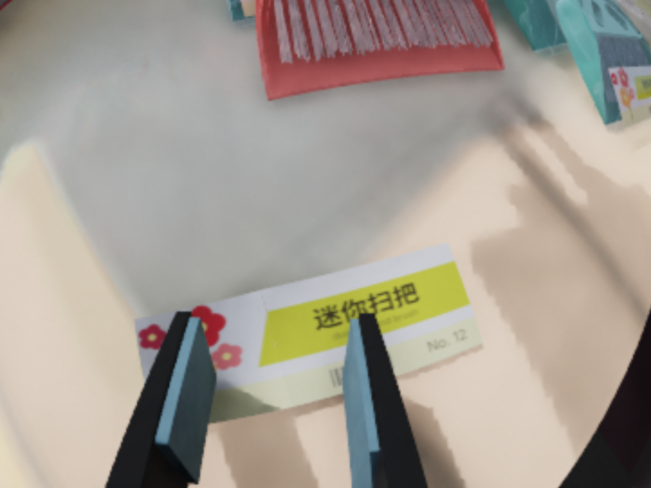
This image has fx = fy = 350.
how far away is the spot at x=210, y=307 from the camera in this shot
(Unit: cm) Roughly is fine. About 11 centimeters from the camera.
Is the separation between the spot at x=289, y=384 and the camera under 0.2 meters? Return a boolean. True
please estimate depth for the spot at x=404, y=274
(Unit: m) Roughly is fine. Around 0.12 meters.
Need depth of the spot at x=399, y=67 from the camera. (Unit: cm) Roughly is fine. Close to 16 centimeters.
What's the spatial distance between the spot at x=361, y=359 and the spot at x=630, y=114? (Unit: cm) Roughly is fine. Looks like 25 centimeters.
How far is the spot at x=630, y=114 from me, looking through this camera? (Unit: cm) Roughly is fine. 17 centimeters.
